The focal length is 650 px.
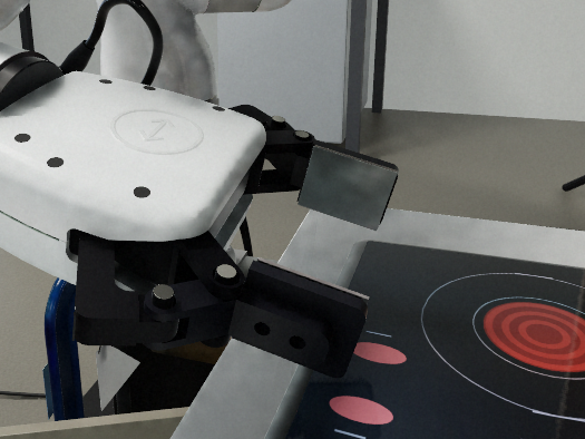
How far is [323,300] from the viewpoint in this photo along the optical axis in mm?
212

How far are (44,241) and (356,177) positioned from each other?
0.452 ft

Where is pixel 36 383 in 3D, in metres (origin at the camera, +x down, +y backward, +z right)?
(0.264, -1.032, -0.413)

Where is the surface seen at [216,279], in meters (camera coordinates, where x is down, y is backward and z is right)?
(0.019, -0.211, -0.025)

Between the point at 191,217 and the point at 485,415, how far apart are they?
5.29 inches

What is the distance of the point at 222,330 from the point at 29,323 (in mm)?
1087

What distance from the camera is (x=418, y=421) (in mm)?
255

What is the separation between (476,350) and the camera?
298 mm

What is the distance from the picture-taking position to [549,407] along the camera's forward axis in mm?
266

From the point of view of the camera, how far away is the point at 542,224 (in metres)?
1.68

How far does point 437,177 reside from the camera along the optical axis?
6.503ft

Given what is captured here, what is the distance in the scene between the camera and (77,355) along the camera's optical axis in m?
0.56

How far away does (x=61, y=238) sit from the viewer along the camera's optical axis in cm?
22.6

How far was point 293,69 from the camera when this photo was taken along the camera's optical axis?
6.831ft

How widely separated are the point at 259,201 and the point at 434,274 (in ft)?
4.68

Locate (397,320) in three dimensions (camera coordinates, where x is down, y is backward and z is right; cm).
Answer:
(4.6, -31.8, 4.8)

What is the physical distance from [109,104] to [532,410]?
0.20 meters
